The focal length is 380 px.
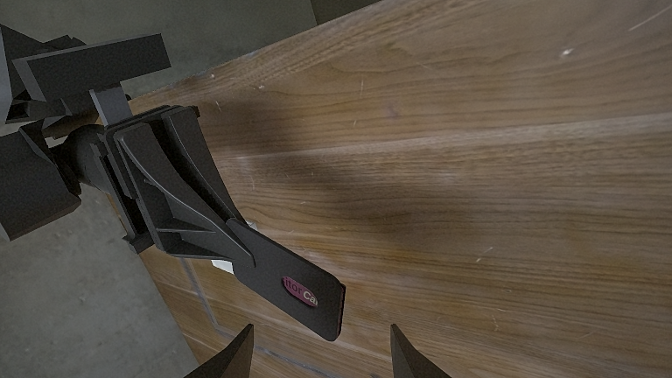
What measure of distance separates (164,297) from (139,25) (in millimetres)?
652

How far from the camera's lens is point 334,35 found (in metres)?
0.313

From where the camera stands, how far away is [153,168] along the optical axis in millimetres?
250

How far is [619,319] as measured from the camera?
0.278 meters

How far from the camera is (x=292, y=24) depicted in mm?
1248

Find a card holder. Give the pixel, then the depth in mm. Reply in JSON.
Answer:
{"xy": [269, 284], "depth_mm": 266}

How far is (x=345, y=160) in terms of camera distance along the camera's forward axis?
369mm

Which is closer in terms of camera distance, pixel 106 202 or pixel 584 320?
pixel 584 320

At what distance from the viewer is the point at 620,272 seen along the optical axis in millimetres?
263

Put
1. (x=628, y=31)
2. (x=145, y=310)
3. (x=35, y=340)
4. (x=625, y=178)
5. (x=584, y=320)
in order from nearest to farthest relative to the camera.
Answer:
(x=628, y=31) < (x=625, y=178) < (x=584, y=320) < (x=35, y=340) < (x=145, y=310)

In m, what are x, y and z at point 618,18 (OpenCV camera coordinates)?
(0.154, -0.093, 0.205)

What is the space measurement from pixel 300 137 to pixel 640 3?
280 millimetres

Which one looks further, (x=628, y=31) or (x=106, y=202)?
(x=106, y=202)

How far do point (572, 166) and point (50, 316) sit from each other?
0.941 meters

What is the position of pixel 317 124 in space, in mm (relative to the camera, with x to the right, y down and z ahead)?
(-19, -63, 370)

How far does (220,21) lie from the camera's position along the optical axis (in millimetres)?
1046

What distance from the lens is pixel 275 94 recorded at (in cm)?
38.6

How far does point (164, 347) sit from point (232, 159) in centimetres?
69.6
